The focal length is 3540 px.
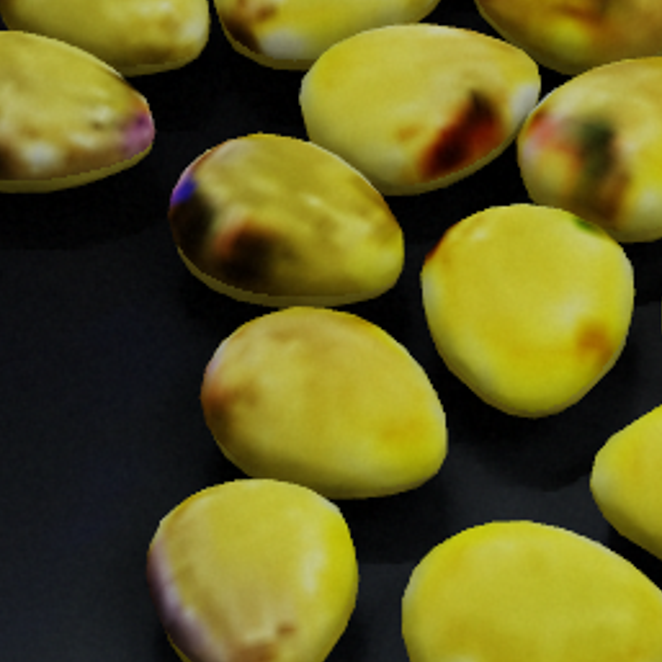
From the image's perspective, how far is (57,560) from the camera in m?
0.400

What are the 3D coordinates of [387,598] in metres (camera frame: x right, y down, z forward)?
(0.006, 0.030, 0.393)

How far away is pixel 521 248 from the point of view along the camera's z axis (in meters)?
0.407

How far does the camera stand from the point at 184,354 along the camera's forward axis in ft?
1.377

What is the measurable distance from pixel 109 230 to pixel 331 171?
0.102ft

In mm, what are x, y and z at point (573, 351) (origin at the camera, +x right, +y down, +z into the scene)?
(27, 2, 400)

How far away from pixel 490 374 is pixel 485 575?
1.25 inches

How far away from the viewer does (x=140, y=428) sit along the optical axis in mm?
412

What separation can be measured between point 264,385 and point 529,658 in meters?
0.048

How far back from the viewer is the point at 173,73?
452 mm

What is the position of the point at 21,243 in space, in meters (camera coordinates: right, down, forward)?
(-0.037, -0.011, 0.433)

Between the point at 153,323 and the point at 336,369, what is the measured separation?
0.034 metres

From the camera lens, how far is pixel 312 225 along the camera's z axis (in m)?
0.413

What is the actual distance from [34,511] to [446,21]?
0.302ft

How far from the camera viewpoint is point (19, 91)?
430mm

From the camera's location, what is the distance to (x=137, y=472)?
0.408 meters

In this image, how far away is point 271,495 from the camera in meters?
0.387
